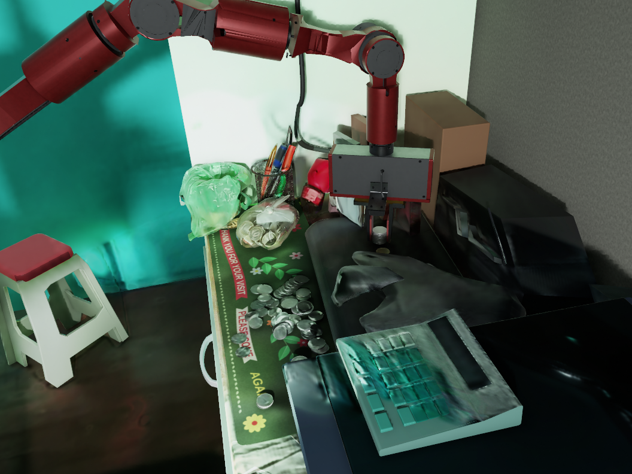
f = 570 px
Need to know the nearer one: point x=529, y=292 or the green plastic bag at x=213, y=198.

The nearer one is point x=529, y=292.

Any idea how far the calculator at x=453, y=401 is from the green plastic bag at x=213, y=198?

673 mm

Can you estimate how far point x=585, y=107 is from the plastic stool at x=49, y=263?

Straight line: 1708 mm.

